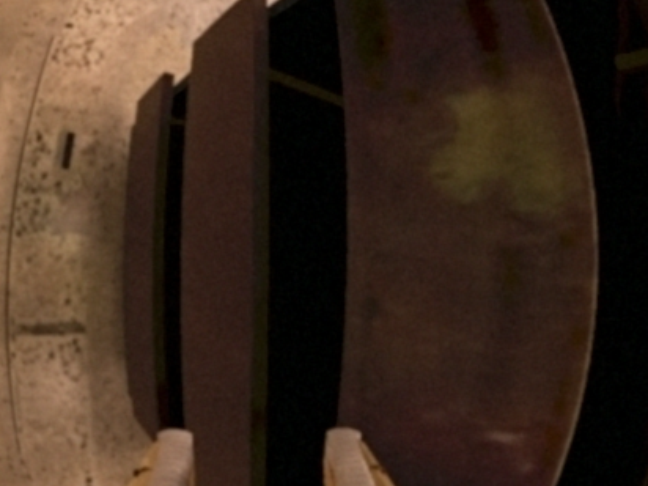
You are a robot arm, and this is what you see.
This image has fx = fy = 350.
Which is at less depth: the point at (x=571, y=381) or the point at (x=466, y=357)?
point at (x=571, y=381)
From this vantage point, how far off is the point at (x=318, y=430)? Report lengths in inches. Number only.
20.1
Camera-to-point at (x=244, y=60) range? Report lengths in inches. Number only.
11.2
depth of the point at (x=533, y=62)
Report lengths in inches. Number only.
5.1
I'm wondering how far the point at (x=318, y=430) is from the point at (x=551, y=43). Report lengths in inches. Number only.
21.9
